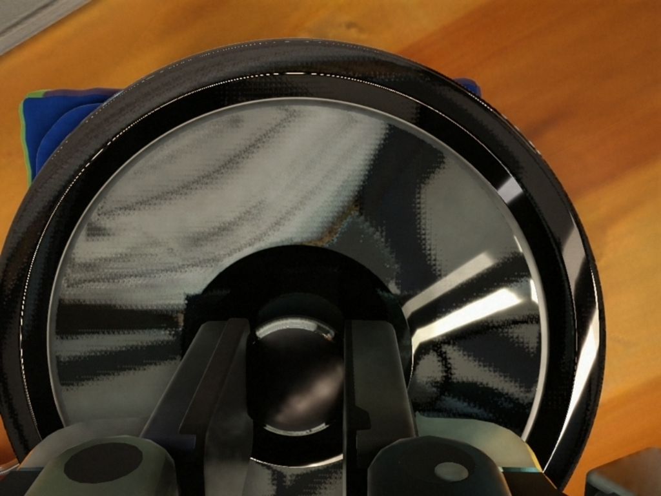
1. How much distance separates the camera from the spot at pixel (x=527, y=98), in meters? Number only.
0.19
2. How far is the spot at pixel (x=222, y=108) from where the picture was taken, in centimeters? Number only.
11
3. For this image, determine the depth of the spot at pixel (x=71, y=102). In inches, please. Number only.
4
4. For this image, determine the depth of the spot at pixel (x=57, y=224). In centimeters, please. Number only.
11
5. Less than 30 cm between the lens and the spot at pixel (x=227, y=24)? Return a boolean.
True
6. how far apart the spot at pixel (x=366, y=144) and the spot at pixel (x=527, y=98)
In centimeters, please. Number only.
10
